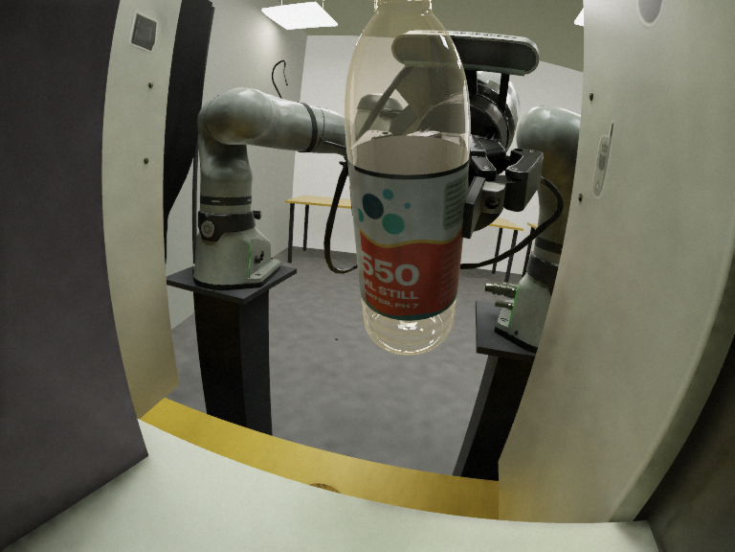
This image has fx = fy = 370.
> What is the distance between the camera and the clear plastic bottle at (387, 146)?
15.0 centimeters.
> What is the distance between the camera and pixel (337, 382)?
207.0 centimeters.
> What is the distance between the camera and pixel (334, 506)?
14.5 centimeters.
> What is the distance between the camera and pixel (428, 427)?
174.2 centimeters.
> What is the distance between the camera and pixel (35, 260)?
9.2 centimeters.
> What is the distance between the camera and pixel (410, 473)?
55.5 centimeters.
> Which sits in front relative to the camera, pixel (574, 301) or pixel (488, 201)?
Pixel (488, 201).
> How far is pixel (428, 427) located from the clear plastic bottle at (387, 146)?
181.4 centimeters.
